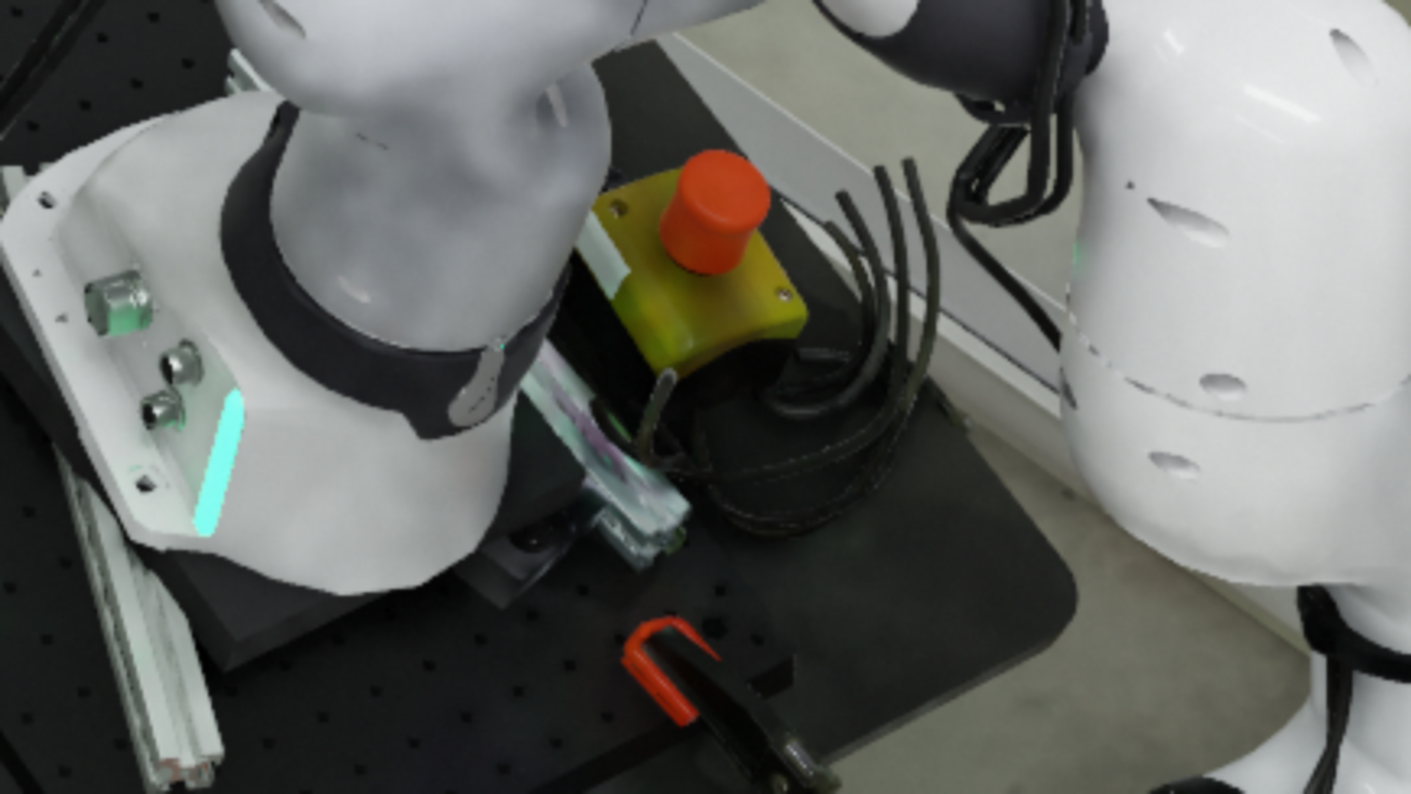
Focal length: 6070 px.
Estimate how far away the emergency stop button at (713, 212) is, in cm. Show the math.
True size ≈ 5.0 cm
Endpoints: (686, 269), (742, 156)
Size in pixels = √((742 − 686)² + (269 − 156)²) = 126 px
Depth = focal length × true size ÷ size in pixels = 6070 × 5.0 ÷ 126 = 240.9 cm
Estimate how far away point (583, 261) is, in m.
2.451
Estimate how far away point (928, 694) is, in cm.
241.4
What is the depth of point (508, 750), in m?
2.322
